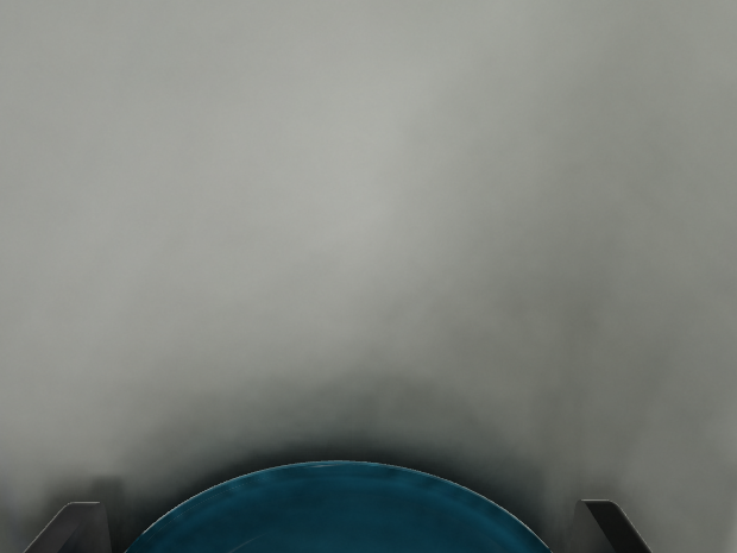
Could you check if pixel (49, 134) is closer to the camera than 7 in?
yes

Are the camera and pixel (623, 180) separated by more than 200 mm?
no

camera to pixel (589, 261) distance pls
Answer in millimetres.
90 mm

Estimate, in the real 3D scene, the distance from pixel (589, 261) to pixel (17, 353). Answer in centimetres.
10.3 cm

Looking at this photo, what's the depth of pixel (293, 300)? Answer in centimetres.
9.1 cm

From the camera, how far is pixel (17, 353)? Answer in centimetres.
9.3 cm

